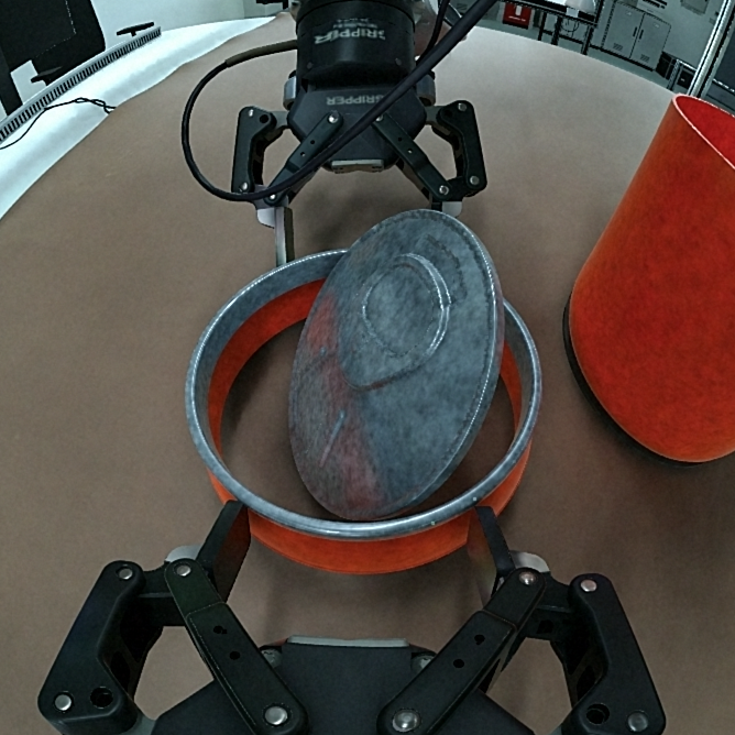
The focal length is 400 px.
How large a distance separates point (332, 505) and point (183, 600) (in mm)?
92

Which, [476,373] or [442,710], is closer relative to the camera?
[442,710]

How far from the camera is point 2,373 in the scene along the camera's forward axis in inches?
9.48

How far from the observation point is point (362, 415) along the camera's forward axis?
16.4cm

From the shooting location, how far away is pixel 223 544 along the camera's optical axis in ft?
0.386

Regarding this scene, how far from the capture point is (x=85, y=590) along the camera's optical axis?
0.559ft

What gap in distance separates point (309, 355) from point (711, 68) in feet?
4.231

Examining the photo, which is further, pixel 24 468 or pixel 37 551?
pixel 24 468

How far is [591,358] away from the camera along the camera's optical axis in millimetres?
221

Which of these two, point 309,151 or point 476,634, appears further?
point 309,151

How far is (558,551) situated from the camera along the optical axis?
191 mm

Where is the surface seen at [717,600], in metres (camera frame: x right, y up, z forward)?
(0.232, -0.156, 0.162)

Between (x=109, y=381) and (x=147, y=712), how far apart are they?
0.213 metres

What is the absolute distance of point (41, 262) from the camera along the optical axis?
0.305 metres

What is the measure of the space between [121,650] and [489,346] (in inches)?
5.63

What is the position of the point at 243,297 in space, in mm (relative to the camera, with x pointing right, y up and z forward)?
(-67, 38, 210)

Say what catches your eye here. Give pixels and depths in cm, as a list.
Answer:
- large orange can (645, 338): 17.3 cm

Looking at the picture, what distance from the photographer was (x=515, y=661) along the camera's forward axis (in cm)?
16.1
